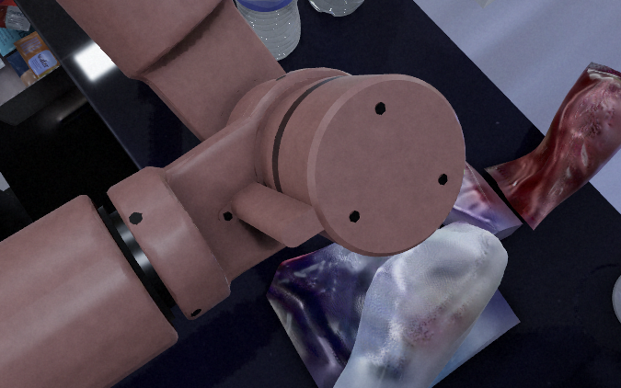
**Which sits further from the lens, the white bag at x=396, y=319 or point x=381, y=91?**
That's the white bag at x=396, y=319.

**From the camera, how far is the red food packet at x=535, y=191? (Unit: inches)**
Looks like 19.0 inches.

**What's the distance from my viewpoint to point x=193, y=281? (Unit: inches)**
The depth is 8.5 inches.

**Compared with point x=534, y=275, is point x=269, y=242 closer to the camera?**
Yes

